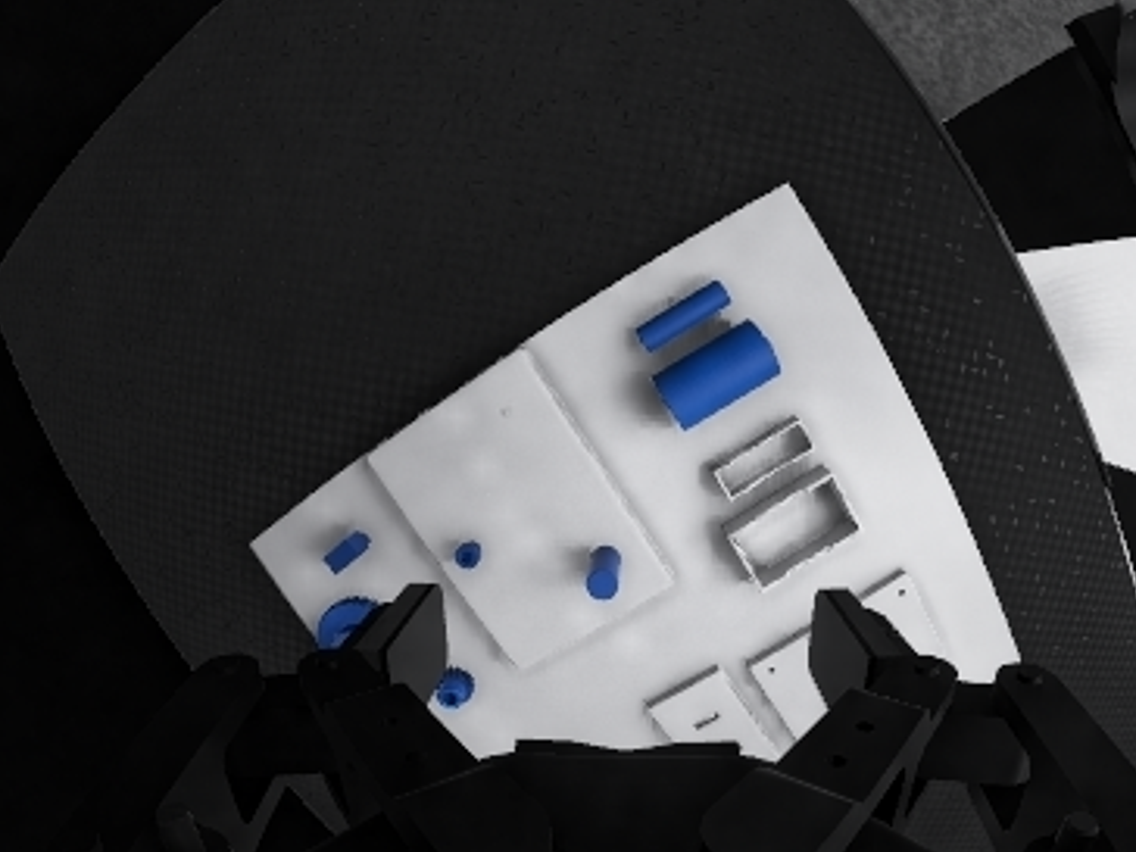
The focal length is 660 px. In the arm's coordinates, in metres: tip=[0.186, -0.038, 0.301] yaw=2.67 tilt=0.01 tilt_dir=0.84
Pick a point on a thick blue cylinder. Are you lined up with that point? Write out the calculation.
Thick blue cylinder: at (706, 369)
Where the gripper would land: (631, 454)
Offset right in the image ≈ 0.035 m
Offset up in the image ≈ 0.047 m
Image right, in the arm's axes = (cos(yaw), sin(yaw)) = (cos(2.67), sin(2.67)) = (-0.891, 0.454)
Image up, in the arm's axes = (-sin(yaw), cos(yaw)) = (-0.454, -0.891)
Move = offset right · image right + offset up · image up = 0.035 · (-0.891, 0.454) + 0.047 · (-0.454, -0.891) = (-0.053, -0.026) m
New position = tip + move = (0.186, -0.038) + (-0.053, -0.026) = (0.133, -0.064) m
Distance to move = √((-0.053)² + (-0.026)²) = 0.059 m
Lined up (within 0.02 m)? 0.059 ≥ 0.02, so no
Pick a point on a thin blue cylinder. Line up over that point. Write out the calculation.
Thin blue cylinder: at (706, 294)
Where the gripper would land: (631, 454)
Offset right in the image ≈ 0.036 m
Offset up in the image ≈ 0.085 m
Image right, in the arm's axes = (cos(yaw), sin(yaw)) = (cos(2.67), sin(2.67)) = (-0.891, 0.454)
Image up, in the arm's axes = (-sin(yaw), cos(yaw)) = (-0.454, -0.891)
Move = offset right · image right + offset up · image up = 0.036 · (-0.891, 0.454) + 0.085 · (-0.454, -0.891) = (-0.071, -0.059) m
New position = tip + move = (0.186, -0.038) + (-0.071, -0.059) = (0.115, -0.097) m
Distance to move = √((-0.071)² + (-0.059)²) = 0.092 m
Lined up already (within 0.02 m)? 0.092 ≥ 0.02, so no
